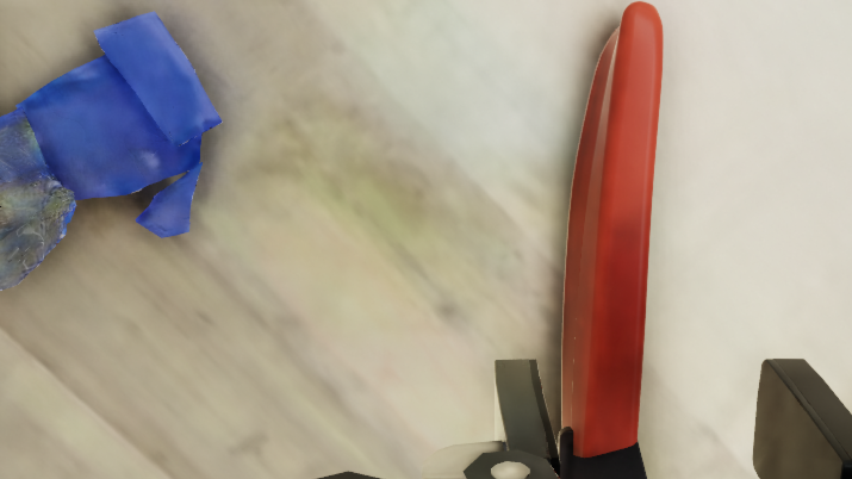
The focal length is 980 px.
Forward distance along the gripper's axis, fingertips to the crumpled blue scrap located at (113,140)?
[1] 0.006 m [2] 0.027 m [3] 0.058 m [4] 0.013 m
2

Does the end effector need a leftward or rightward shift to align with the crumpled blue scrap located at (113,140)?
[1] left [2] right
1

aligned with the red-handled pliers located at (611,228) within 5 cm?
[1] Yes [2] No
1

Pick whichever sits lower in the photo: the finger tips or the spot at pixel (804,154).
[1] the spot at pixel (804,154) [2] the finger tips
2

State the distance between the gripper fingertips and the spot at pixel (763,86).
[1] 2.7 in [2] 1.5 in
1

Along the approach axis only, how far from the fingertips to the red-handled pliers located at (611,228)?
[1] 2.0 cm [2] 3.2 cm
1

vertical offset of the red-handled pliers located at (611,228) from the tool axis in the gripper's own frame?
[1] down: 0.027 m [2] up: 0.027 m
2

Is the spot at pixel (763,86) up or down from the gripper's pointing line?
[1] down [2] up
2

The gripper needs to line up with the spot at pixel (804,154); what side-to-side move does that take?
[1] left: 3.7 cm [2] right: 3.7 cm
2

